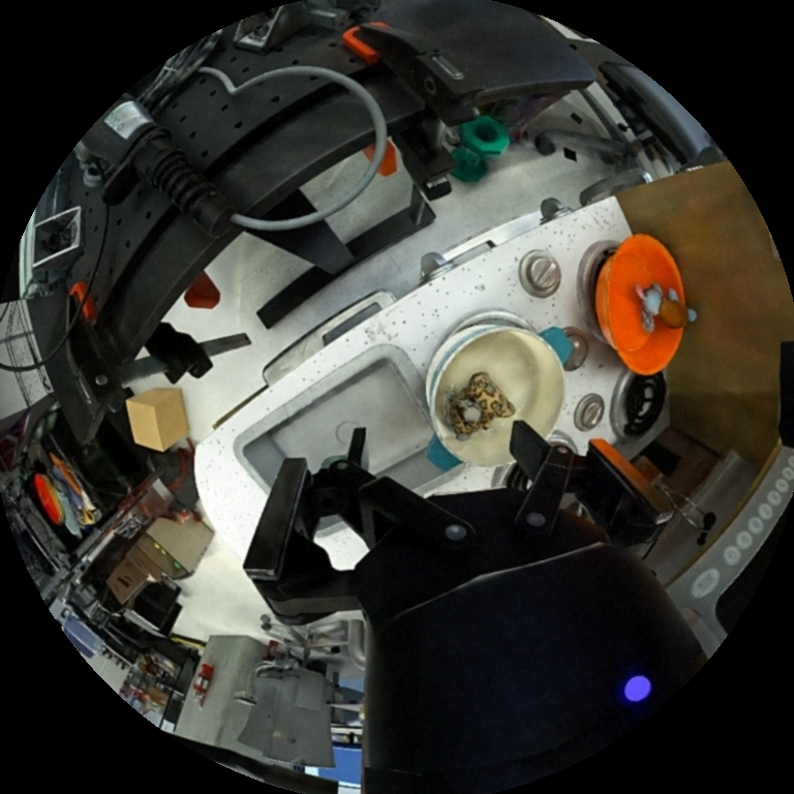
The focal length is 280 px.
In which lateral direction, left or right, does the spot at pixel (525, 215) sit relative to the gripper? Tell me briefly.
Hmm, right.

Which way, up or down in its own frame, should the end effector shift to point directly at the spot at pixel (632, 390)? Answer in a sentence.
Move the gripper down.

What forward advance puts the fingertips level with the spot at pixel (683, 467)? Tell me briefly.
Still 38 millimetres.

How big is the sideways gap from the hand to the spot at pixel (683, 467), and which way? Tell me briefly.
409 millimetres to the right, approximately.

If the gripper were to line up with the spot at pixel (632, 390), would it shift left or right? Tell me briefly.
Right, I think.

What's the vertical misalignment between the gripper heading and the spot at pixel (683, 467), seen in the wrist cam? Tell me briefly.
Just 110 millimetres down.

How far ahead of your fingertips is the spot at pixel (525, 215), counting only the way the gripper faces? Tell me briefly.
257 millimetres from the fingertips.

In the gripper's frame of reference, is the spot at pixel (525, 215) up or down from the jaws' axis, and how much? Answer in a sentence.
Go 230 millimetres up.

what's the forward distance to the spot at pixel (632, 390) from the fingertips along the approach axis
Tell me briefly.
108 millimetres in the pointing direction.

